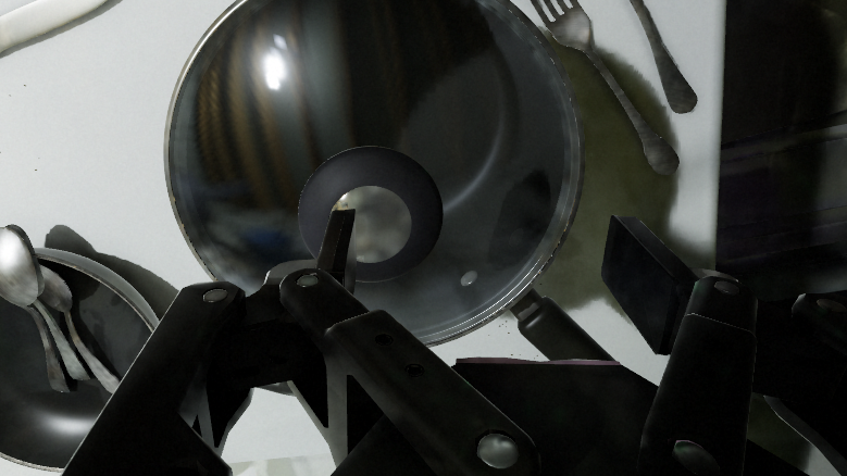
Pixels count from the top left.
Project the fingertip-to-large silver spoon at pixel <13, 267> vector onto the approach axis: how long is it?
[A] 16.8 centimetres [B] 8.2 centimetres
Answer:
[A]
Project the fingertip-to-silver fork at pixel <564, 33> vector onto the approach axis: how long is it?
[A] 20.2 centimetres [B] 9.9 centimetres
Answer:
[A]
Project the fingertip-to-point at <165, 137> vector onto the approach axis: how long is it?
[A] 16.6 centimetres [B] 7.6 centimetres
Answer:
[B]
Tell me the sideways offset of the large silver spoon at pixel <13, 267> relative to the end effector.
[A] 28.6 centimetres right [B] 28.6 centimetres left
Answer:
[B]
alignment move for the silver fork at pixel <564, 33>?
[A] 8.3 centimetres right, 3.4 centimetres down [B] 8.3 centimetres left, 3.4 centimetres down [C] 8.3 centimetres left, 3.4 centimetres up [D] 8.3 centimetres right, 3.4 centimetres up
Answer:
[D]
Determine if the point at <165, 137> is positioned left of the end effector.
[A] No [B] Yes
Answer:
[B]
